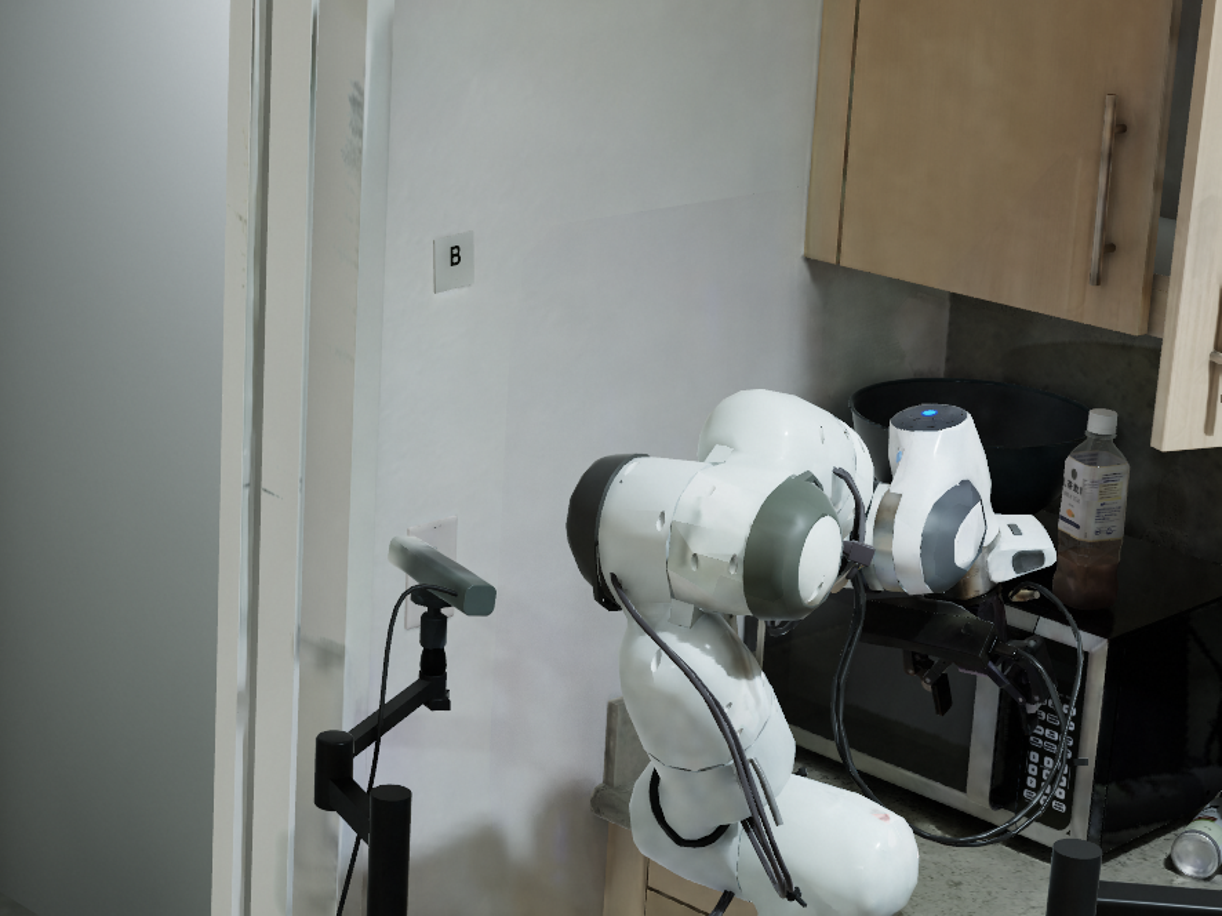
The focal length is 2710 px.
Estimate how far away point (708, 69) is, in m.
2.976
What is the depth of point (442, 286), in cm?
275.5
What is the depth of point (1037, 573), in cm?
304.3
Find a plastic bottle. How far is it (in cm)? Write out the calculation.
Location: (1099, 513)
Edges: (1059, 517), (1123, 524)
Span in the image = √((1123 - 1059)² + (524 - 517)²) = 64 px
Physical span ≈ 6.8 cm
Depth = focal length × physical span / span in the image = 2710 × 6.8 / 64 = 287.9 cm
